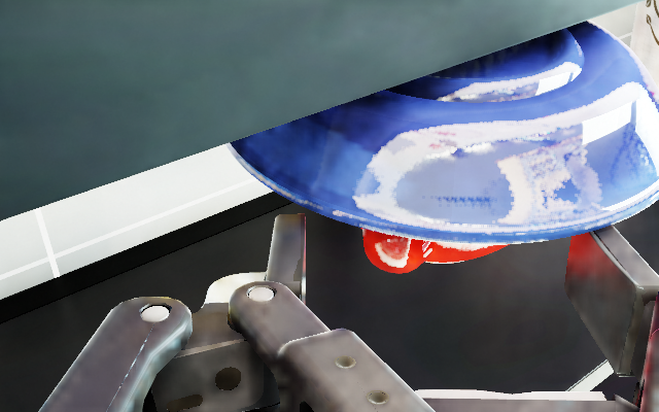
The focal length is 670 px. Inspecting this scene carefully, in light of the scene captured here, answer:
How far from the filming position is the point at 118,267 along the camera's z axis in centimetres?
52.9

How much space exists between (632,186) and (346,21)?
82mm

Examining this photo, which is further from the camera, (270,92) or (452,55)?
(452,55)

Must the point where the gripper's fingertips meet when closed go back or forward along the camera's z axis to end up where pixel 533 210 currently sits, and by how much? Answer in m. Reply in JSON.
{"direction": "back", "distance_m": 0.025}

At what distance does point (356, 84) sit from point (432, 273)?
409 millimetres

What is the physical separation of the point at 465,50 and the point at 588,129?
1.34 inches

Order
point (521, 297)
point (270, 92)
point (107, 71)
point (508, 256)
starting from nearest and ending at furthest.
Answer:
point (107, 71)
point (270, 92)
point (521, 297)
point (508, 256)

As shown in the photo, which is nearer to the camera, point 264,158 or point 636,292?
point 636,292

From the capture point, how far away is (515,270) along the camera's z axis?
0.537 meters

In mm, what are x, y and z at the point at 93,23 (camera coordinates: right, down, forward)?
(-35, -27, 98)

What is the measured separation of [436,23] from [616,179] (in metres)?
0.057

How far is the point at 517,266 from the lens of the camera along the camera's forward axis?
1.774 ft

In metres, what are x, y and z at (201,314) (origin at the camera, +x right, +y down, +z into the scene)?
(-0.024, 0.020, 0.127)

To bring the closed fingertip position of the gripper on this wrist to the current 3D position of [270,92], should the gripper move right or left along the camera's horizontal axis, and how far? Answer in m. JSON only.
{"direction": "left", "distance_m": 0.038}

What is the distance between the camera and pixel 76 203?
1.633 feet

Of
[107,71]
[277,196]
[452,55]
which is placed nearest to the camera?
[107,71]

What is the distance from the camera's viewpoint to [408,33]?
140 mm

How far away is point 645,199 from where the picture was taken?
0.160 metres

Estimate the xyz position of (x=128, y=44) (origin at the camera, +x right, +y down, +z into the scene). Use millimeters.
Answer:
(-31, -25, 103)

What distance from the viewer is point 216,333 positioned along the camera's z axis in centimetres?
12.1

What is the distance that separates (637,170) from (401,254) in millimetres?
61

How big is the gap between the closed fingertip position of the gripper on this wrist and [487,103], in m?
0.037

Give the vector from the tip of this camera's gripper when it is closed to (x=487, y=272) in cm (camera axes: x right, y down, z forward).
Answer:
(9.8, 4.4, 35.9)

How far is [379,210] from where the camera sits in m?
0.153

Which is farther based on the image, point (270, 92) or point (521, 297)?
point (521, 297)

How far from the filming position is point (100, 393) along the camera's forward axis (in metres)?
0.096
